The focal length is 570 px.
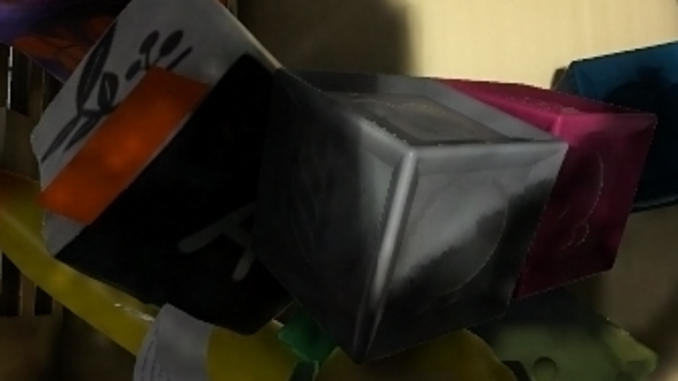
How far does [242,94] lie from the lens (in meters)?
0.15

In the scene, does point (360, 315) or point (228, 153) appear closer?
point (360, 315)

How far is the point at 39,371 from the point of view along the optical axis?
248 millimetres

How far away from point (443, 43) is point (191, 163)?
0.15m

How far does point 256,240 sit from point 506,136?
0.07m

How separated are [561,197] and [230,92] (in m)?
0.09

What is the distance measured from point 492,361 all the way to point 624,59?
120 millimetres

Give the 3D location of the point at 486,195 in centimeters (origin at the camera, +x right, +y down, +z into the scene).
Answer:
(3.4, 0.1, 13.1)

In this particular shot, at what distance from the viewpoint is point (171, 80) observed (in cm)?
14.0

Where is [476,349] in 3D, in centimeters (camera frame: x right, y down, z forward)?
(3.6, 4.2, 14.6)

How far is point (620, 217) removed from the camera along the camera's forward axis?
18.0 centimetres

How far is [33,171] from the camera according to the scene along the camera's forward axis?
246 mm

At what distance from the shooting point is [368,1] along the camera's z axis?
0.27 metres

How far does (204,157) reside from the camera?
15.0cm

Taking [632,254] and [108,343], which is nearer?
[632,254]

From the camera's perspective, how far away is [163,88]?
140 mm

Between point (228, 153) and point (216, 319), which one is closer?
point (228, 153)
